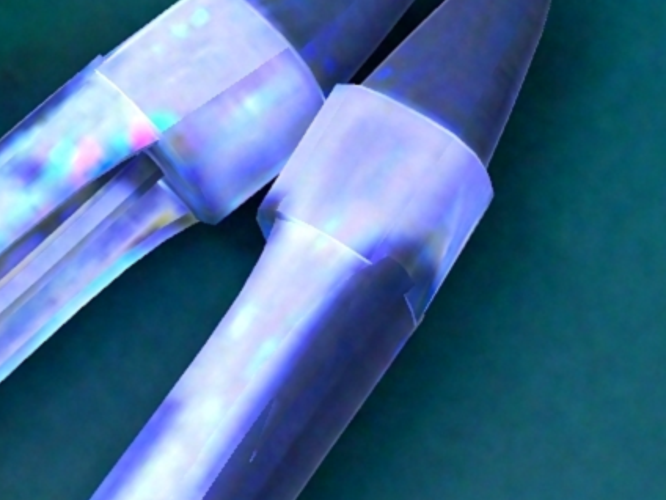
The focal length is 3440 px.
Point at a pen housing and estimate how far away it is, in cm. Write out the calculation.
Pixel: (332, 275)
Endpoints: (275, 183), (442, 281)
Size in the image = sqrt((442 - 275)**2 + (281 - 183)**2) = 194 px
True size ~ 2.2 cm
Depth = focal length * true size / size in the image = 3440 * 2.2 / 194 = 39.0 cm
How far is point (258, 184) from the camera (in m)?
0.393
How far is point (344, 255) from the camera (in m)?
0.373
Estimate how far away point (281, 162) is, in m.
0.392
